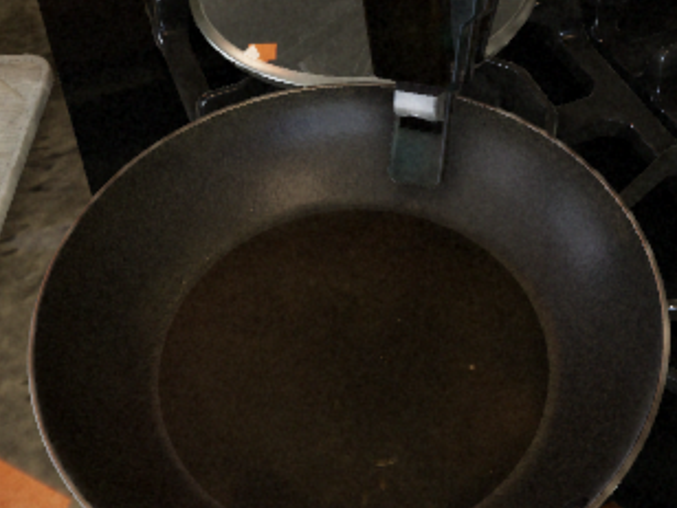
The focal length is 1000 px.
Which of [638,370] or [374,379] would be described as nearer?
[638,370]

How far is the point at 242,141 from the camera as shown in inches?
15.20

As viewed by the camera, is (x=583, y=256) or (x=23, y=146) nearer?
(x=583, y=256)

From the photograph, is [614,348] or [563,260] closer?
[614,348]

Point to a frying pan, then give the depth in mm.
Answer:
(258, 366), 350 mm

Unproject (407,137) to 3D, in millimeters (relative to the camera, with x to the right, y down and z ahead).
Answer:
(26, -44, 379)

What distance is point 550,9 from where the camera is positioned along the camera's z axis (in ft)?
1.798

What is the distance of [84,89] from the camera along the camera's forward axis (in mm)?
606

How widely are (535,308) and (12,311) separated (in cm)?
27.5

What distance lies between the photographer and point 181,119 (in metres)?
0.582

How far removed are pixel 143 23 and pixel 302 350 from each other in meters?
0.363

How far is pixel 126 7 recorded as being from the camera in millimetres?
658

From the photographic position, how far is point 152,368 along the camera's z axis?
352mm

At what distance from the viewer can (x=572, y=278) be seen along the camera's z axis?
0.353 m

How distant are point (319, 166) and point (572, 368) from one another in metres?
0.126

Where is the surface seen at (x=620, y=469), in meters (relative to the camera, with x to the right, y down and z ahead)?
(0.078, 0.060, 0.278)

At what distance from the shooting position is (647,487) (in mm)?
415

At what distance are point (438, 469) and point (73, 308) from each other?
0.133 metres
